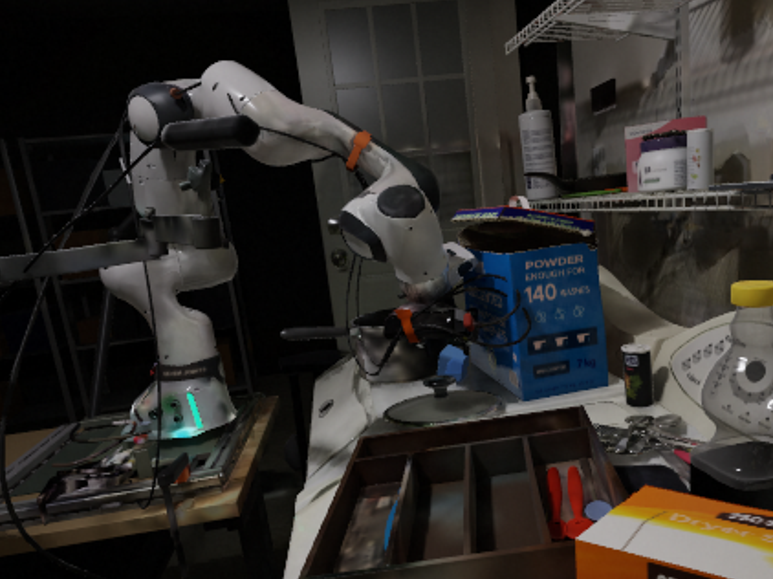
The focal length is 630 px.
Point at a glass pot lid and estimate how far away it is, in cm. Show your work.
Position in the image: (405, 411)
Edges: (402, 401), (501, 401)
Size in pixels = 501 − 402 = 99 px
Actual size ≈ 16.9 cm
Distance = focal length × actual size ÷ size in pixels = 630 × 16.9 ÷ 99 = 107.5 cm
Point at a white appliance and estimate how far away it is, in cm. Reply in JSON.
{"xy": [328, 413], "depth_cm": 125.0}
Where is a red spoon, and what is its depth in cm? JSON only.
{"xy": [577, 528], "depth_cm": 58.8}
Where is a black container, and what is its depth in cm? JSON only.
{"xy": [737, 464], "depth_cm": 52.2}
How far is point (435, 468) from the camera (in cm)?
74.1
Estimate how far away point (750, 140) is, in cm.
122.8
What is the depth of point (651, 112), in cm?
154.6
